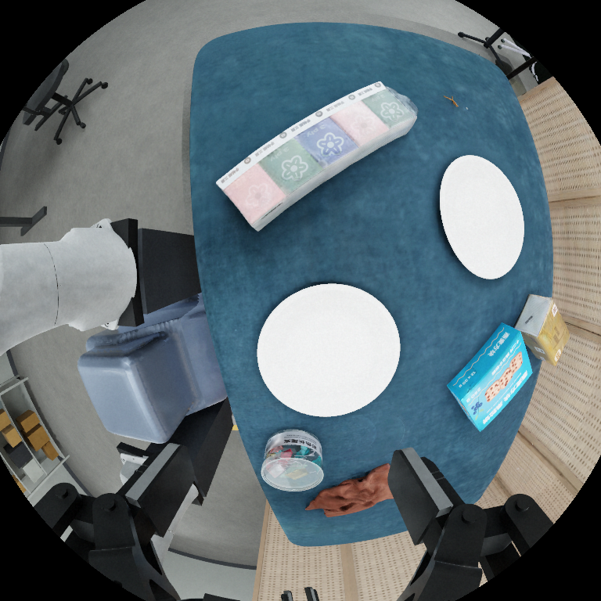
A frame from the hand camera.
the blue cookie box located at x=487, y=386 distance to camera: 28.6 centimetres
claw alignment to pixel x=343, y=199: Right by 6.3 centimetres, then up by 19.6 centimetres
pixel x=274, y=240 ahead of fingertips along the gripper's axis: 22.4 centimetres
the blue cookie box located at x=487, y=386 horizontal side vs hand: Right
EE-frame vertical error pixel x=274, y=240: Up by 13.9 centimetres
pixel x=452, y=296 approach depth from fingertips: 23.1 centimetres
pixel x=274, y=240 lateral position vs fingertips: Left by 3.0 centimetres
gripper-frame in-plane fingertip move to pixel x=452, y=296: Right by 24.2 centimetres, then up by 6.5 centimetres
